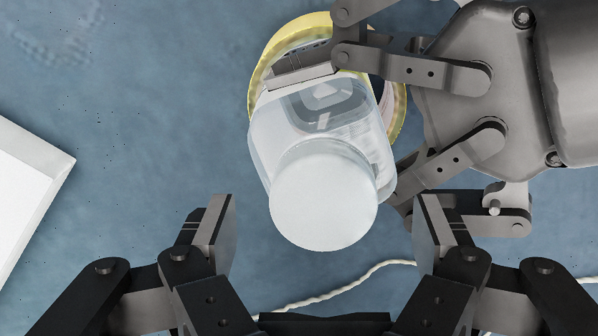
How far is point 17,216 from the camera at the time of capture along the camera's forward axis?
380mm

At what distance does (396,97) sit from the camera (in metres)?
0.321

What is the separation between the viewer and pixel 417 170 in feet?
0.846

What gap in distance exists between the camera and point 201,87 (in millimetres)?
380

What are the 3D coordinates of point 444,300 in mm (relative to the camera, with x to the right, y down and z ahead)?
(33, 30, 128)

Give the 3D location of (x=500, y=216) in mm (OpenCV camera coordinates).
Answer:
(93, 22, 260)

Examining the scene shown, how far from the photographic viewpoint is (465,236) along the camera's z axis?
0.174m

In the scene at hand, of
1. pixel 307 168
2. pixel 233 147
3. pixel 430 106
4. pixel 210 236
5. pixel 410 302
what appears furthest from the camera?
pixel 233 147

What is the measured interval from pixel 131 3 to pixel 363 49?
0.599 feet

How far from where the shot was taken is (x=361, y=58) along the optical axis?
0.247m

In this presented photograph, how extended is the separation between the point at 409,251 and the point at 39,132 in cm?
27.4

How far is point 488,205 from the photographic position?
26.7 centimetres

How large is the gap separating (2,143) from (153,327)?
0.263m

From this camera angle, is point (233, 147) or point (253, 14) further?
point (233, 147)

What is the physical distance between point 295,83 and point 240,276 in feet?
0.702

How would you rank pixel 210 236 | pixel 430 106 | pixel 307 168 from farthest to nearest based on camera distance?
1. pixel 430 106
2. pixel 307 168
3. pixel 210 236

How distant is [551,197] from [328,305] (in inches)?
7.25

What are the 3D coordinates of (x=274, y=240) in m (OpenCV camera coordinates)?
(-0.018, 0.053, 0.424)

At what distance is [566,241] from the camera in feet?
1.361

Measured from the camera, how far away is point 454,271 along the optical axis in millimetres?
148

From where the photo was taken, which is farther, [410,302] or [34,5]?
[34,5]

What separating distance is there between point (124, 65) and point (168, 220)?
0.377ft

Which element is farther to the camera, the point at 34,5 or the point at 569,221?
the point at 569,221
